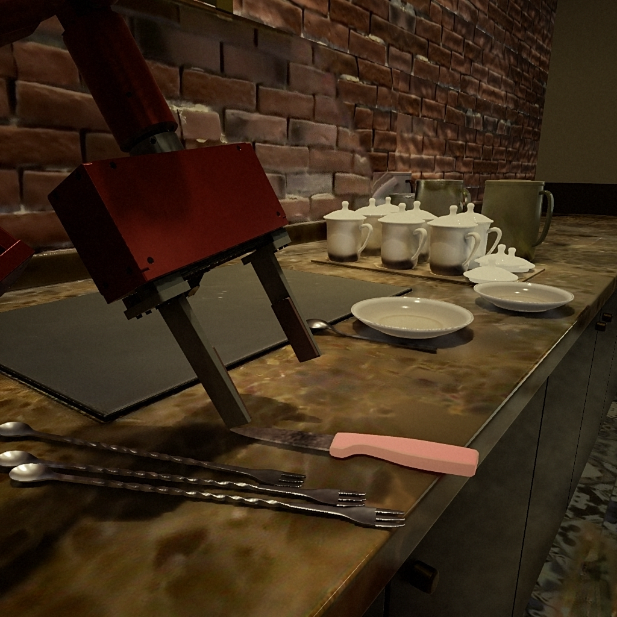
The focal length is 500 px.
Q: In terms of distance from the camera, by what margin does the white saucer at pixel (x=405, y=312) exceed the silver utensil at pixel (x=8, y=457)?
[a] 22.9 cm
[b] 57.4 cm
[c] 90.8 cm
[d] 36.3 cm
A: d
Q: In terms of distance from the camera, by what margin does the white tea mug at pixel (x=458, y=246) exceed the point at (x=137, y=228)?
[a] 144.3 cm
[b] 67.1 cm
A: b
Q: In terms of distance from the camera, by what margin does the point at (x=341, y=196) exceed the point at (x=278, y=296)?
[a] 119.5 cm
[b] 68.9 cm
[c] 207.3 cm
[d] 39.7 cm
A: a
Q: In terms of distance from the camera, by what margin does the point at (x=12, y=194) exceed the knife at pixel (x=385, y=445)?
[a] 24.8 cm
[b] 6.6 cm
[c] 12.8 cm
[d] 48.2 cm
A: d
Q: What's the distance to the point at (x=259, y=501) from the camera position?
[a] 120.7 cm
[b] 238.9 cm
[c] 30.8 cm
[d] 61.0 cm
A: c
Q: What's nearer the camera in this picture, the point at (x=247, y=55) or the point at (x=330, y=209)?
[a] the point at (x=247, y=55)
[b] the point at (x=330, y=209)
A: a
